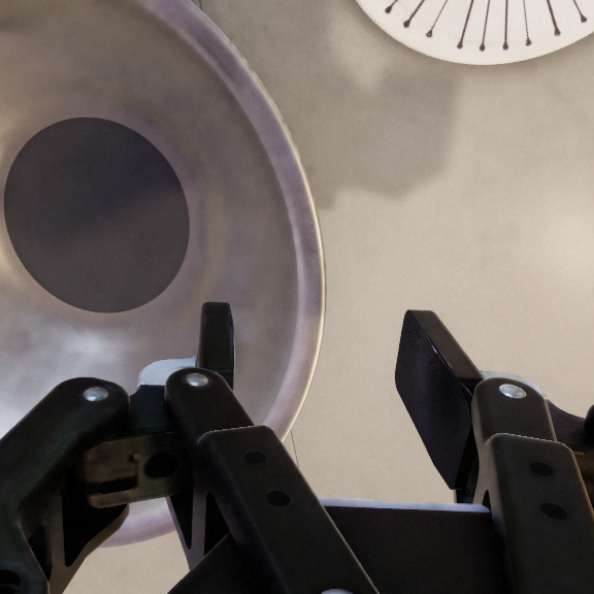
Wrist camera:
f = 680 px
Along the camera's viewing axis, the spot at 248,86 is 0.165 metres out.
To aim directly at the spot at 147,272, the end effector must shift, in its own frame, down.
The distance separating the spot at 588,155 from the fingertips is 0.123 metres.
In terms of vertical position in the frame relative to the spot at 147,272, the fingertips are further down.
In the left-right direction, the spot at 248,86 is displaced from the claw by 0.017 metres to the left.
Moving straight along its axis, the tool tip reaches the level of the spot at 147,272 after 0.101 metres.
